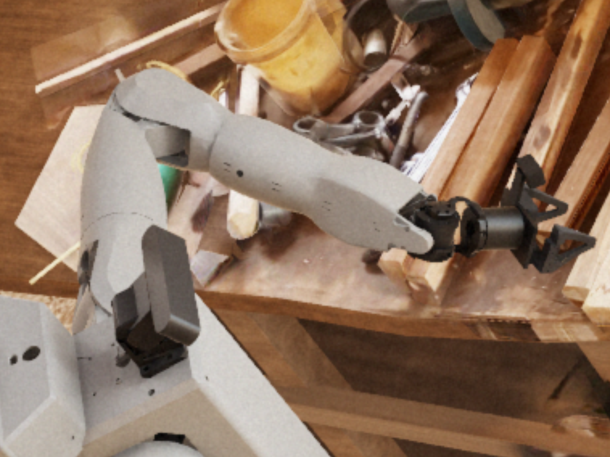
the knotty wooden block at [554, 123] distance to camera: 4.60 metres.
the point at [8, 332] camera range: 3.74 metres.
the yellow tub at [288, 37] distance from lens: 4.84 metres.
point-to-point distance the point at [34, 338]–the yellow tub at [288, 37]: 1.24 metres.
range to the point at [34, 338]: 3.71 metres.
nearest to cam (the point at [285, 68]|the point at [494, 214]): The point at [494, 214].
